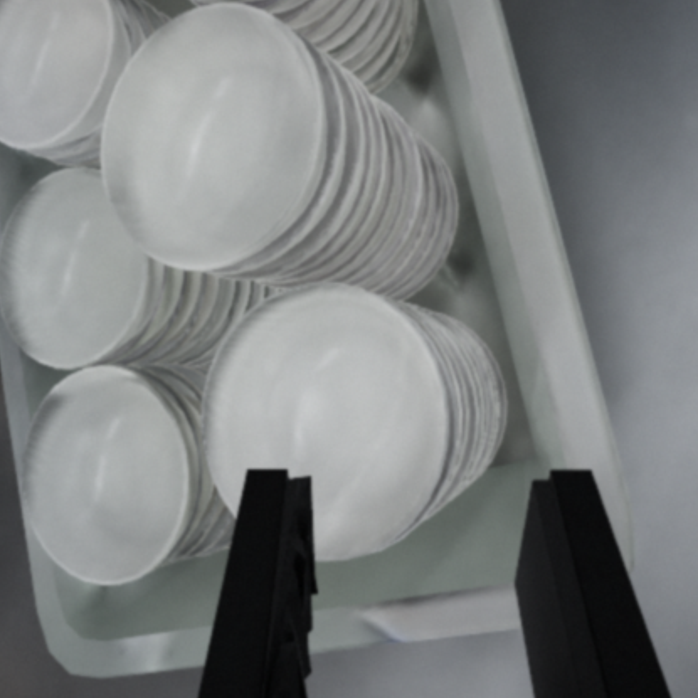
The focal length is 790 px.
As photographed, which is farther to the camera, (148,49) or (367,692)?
(367,692)

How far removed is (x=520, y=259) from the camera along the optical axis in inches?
9.42

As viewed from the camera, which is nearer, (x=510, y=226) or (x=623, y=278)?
(x=510, y=226)

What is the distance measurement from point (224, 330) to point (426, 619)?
0.463 feet

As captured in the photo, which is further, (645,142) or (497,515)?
(645,142)

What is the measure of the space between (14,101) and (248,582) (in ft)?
0.919

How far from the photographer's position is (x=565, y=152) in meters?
0.335

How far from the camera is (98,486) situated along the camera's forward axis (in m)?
0.295

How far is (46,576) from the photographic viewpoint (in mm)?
318

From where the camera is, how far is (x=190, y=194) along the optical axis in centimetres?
24.3

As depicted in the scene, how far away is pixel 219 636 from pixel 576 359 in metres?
0.157

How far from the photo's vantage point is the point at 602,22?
33.1 cm

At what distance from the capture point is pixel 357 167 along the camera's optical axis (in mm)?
219

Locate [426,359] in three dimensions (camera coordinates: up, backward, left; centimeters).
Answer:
(-0.3, -19.6, -1.9)

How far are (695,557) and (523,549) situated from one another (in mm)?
211

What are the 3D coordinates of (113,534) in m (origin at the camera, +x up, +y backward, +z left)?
(-0.067, -0.288, 0.085)

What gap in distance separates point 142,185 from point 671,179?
0.687ft

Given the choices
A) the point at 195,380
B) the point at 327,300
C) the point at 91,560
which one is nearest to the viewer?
the point at 327,300

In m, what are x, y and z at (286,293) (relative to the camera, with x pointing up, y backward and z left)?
(0.015, -0.214, 0.017)

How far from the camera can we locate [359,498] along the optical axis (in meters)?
0.223

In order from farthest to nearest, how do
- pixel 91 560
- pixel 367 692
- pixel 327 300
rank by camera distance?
pixel 367 692 > pixel 91 560 > pixel 327 300

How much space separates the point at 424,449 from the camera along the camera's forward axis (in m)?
0.214

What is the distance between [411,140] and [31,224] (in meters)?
0.151
